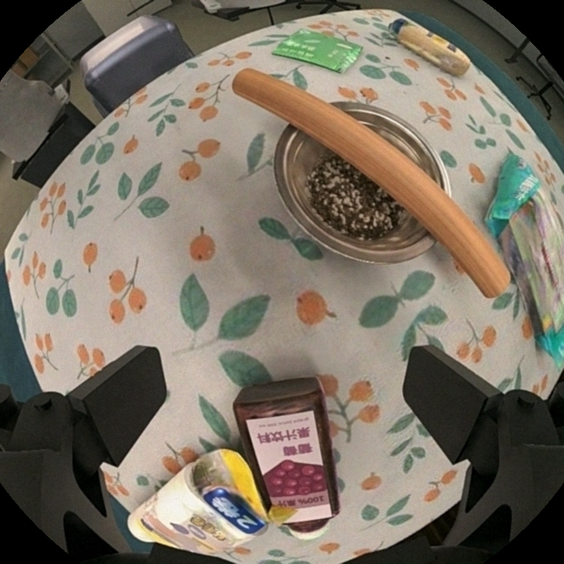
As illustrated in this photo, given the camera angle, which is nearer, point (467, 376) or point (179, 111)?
point (467, 376)

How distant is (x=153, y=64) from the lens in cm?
27.0

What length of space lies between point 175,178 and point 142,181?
0.039 meters

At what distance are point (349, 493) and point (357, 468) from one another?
1.40 inches

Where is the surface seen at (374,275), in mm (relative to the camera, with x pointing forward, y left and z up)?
(179, -73, 6)

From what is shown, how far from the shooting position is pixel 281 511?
0.123 metres

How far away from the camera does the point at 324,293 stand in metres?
0.179

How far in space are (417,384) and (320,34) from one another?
1.321ft

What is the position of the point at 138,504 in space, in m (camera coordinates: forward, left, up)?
(0.164, 0.180, -0.279)

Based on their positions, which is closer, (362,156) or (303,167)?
(362,156)

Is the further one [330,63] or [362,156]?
[330,63]

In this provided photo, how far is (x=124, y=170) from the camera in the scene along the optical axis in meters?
0.198

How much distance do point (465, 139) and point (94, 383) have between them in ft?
1.184

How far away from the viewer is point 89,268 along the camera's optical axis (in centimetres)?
19.1

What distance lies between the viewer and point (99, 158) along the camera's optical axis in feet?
0.666

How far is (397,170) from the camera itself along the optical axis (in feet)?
0.380

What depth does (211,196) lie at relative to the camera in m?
0.190
